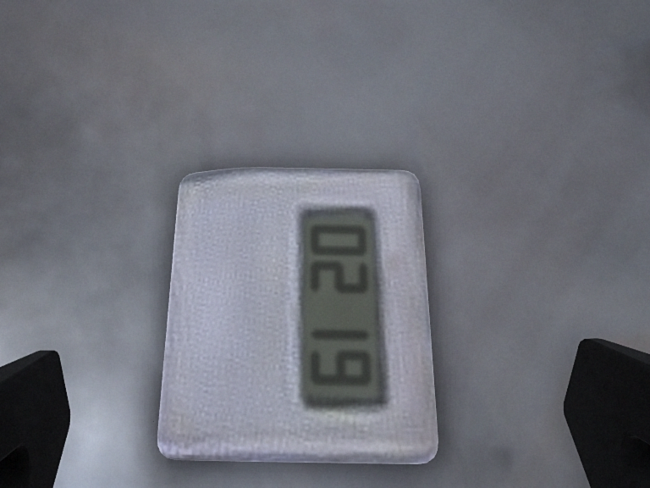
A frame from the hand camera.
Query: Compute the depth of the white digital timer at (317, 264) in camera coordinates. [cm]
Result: Around 11.5cm.
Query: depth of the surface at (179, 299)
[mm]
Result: Around 114mm.
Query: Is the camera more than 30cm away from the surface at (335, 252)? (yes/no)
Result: No.
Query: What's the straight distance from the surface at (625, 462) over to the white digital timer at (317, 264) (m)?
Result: Around 0.060m.
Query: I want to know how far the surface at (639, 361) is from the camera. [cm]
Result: Around 7.6cm.
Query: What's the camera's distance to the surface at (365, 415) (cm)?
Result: Around 10.6cm.
